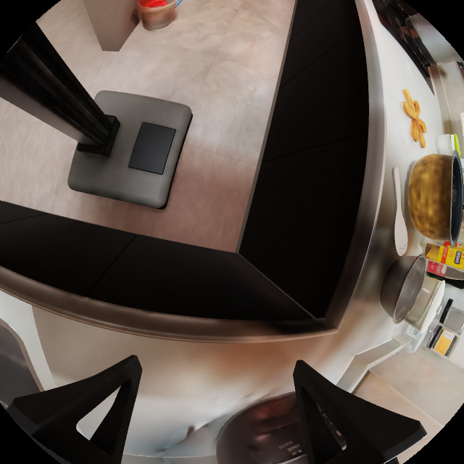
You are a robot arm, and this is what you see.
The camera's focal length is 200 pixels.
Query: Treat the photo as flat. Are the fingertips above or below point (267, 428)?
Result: Above.
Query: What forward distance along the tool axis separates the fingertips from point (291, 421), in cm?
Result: Approx. 9.1 cm.
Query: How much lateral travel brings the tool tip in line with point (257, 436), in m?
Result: 0.056 m right.
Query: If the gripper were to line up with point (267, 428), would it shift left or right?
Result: Right.
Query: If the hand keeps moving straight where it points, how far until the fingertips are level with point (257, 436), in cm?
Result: Approx. 6.9 cm.
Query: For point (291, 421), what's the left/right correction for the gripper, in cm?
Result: 12.2 cm right.
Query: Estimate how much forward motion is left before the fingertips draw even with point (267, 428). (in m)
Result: Approx. 0.084 m.
